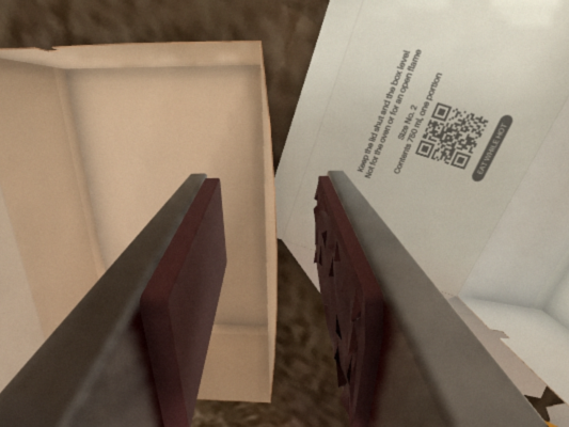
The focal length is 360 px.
Please tell me the depth of the surface at (88, 230) as seen from the camera. Report lengths in centimetres. Just the number. 20.7
Distance from the surface at (206, 54) to the surface at (232, 329)? Report lengths in centimetres. Just the number. 16.2
Give me the depth of the surface at (417, 230). Report lengths in centimetres. Just the number. 20.6
what depth is the surface at (22, 241) at
Report lengths in centimetres. Just the number. 16.2
Nearer to camera: the surface at (126, 223), or the surface at (361, 43)? surface at (361, 43)
For this image, determine the depth of the surface at (206, 54). Report lengths in centimetres. Just the number. 15.1
Please tell me the depth of the surface at (232, 329) as seen from the camera. Report lengths in centimetres. Just the number. 23.1
